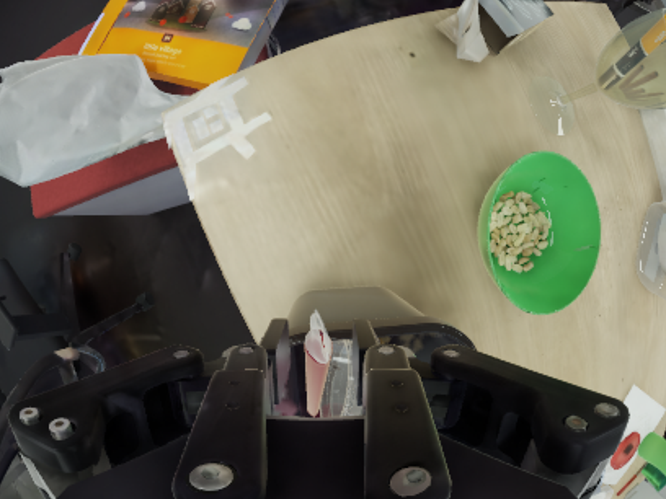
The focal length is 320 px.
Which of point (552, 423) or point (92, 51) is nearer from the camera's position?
point (552, 423)

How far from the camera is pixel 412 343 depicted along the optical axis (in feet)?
0.879

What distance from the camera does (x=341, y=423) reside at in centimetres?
5.6

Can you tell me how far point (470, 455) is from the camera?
43mm

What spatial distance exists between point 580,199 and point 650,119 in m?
0.280

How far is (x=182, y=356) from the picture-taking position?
79mm

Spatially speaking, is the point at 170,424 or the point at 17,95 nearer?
the point at 170,424

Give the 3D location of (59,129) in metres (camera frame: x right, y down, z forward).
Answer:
(-0.338, -0.155, 0.277)

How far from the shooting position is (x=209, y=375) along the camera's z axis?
0.262 feet

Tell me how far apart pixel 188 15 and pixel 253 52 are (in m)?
0.143

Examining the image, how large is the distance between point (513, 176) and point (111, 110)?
50.1 cm

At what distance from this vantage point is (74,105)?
287mm

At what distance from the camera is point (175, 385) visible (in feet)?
0.248

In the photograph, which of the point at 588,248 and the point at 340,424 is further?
the point at 588,248

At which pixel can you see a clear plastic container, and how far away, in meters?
[661,247], 0.282 meters

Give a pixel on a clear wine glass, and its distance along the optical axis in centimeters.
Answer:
(621, 72), 16.5 centimeters

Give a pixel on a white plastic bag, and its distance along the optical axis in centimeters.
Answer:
[23, 116], 22.1 centimeters

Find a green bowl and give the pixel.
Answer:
(532,289)

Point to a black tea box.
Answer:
(493, 15)

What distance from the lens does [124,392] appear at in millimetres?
59

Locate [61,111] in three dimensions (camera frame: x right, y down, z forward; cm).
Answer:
(-33.7, -17.8, 27.2)

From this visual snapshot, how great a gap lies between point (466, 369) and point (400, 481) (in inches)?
1.96
